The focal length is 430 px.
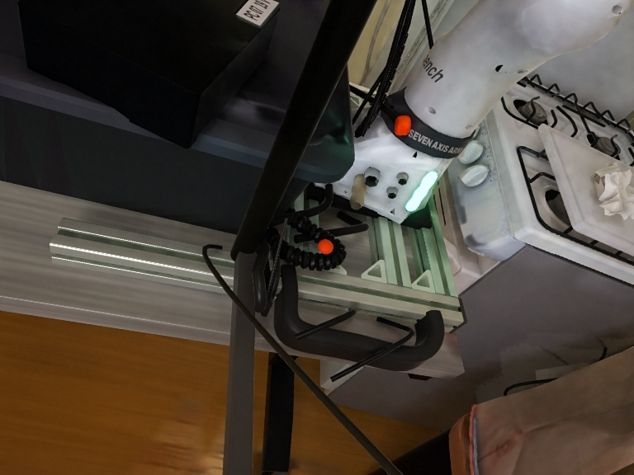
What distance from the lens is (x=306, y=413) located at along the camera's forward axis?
4.339 feet

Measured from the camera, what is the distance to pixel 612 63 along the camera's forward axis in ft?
3.640

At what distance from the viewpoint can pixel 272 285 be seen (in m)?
0.445

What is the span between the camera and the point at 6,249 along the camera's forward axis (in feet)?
1.457

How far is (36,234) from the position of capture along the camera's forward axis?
0.465m

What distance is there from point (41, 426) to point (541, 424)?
3.740ft

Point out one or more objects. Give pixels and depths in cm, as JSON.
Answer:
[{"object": "white napkin", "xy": [608, 189], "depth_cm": 70.4}, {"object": "stove grate", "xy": [625, 260], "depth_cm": 75.2}]

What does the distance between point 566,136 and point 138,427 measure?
1247 mm

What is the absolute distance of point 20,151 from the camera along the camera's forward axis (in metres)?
0.441

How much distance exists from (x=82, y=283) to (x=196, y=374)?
904 millimetres

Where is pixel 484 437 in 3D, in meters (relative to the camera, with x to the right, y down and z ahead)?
(0.332, 0.396, 0.844)

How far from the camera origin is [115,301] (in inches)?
17.87

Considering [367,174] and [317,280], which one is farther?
[367,174]

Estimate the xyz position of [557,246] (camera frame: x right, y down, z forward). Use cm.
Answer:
(40.3, 1.6, 71.5)

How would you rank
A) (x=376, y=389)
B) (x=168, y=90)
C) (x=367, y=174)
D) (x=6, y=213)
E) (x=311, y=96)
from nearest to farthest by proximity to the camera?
(x=311, y=96) → (x=168, y=90) → (x=6, y=213) → (x=367, y=174) → (x=376, y=389)

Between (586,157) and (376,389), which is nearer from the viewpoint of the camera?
(586,157)

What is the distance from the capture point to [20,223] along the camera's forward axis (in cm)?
46.5

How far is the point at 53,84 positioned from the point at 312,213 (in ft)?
1.006
